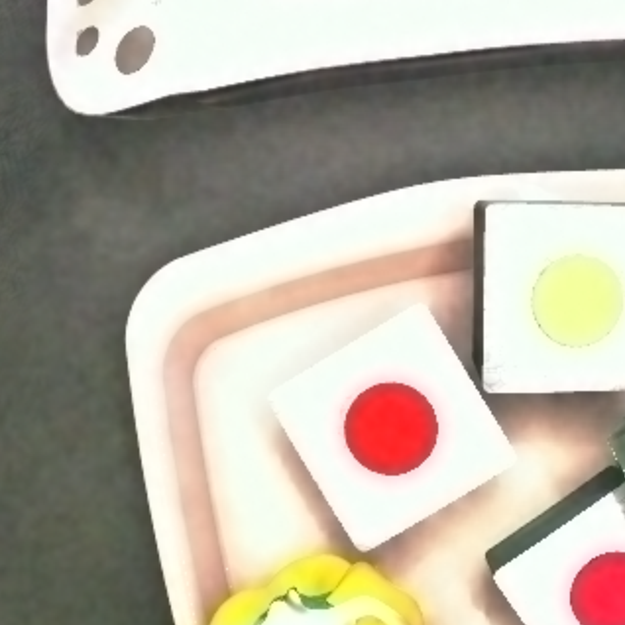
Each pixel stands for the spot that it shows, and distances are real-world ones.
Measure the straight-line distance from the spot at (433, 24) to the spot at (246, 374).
Around 0.087 m, point to point.
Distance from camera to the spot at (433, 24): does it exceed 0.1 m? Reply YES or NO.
YES
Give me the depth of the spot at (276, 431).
The spot at (276, 431) sits about 0.156 m away.
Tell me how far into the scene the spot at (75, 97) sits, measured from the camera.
That's 0.151 m.
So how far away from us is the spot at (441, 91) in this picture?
0.163 m or so.
